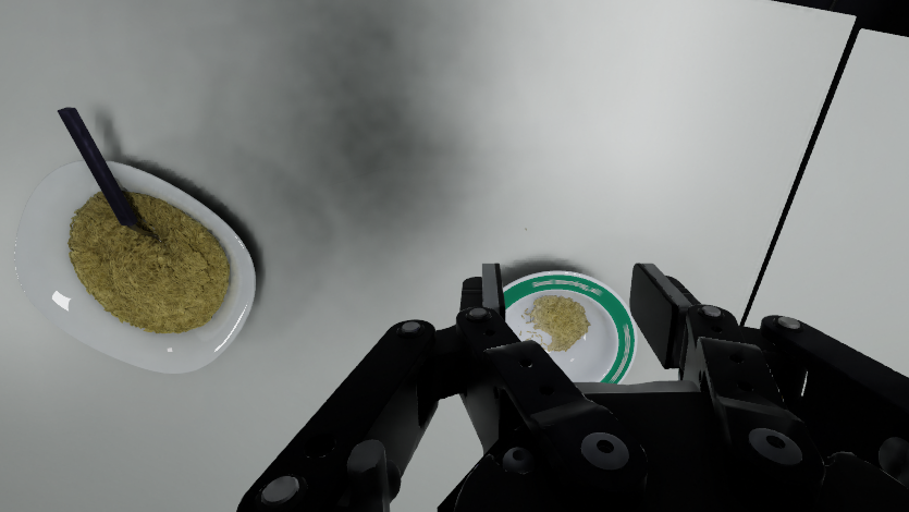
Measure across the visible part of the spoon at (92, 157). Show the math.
Actual size ≈ 12.8 cm
Opposite edges: (61, 109), (142, 235)
Size in the image = √((142 − 61)² + (235 − 109)²) = 150 px
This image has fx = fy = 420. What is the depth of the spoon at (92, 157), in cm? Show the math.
Depth = focal length × actual size / size in the image = 420 × 12.8 / 150 = 35.8 cm
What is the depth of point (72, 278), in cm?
42.6
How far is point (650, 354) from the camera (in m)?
0.484
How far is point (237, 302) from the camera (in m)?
0.419
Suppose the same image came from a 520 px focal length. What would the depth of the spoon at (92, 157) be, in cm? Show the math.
Depth = focal length × actual size / size in the image = 520 × 12.8 / 150 = 44.4 cm
